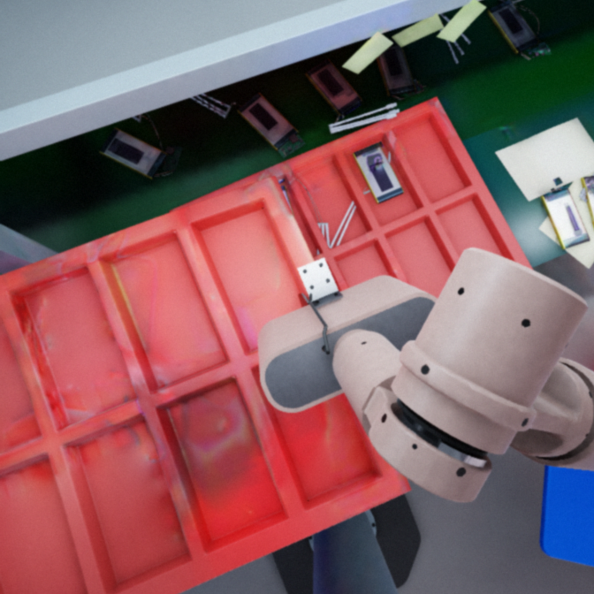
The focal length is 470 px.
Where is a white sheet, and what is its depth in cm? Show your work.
Location: (527, 165)
Endpoints: (539, 133), (563, 185)
Size in the image = √((563 - 539)² + (185 - 133)²) = 57 px
Real size ≈ 11.6 cm
Depth = focal length × real size / size in the image = 470 × 11.6 / 57 = 95.6 cm
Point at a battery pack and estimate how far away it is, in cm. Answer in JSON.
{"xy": [506, 18], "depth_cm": 97.1}
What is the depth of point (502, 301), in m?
0.19
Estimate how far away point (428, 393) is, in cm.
20.0
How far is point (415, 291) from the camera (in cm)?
36.6
